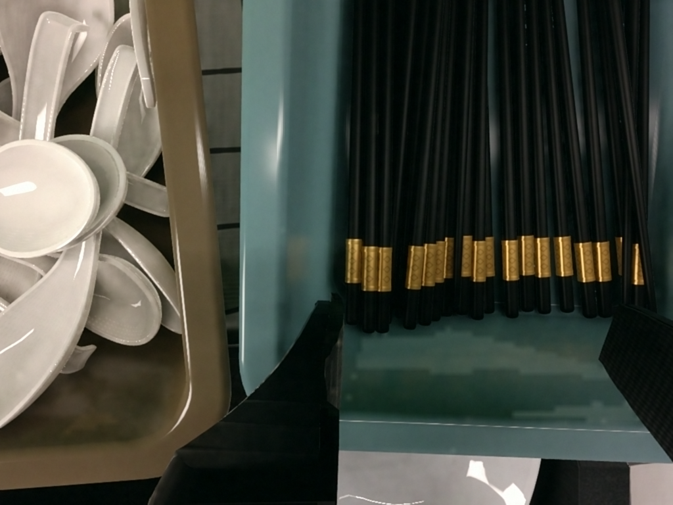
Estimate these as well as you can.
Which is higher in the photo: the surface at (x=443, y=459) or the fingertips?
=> the fingertips
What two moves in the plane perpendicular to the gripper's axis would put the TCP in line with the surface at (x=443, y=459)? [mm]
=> right: 19 mm and down: 126 mm
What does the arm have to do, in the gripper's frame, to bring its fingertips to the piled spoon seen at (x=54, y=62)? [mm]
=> left: 148 mm, up: 69 mm and forward: 78 mm
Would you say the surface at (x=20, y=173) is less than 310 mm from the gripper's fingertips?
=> yes
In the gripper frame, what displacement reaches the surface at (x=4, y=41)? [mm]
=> left: 171 mm, up: 77 mm and forward: 88 mm
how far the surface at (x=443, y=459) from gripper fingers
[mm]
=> 137 mm
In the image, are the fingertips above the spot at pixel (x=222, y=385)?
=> yes
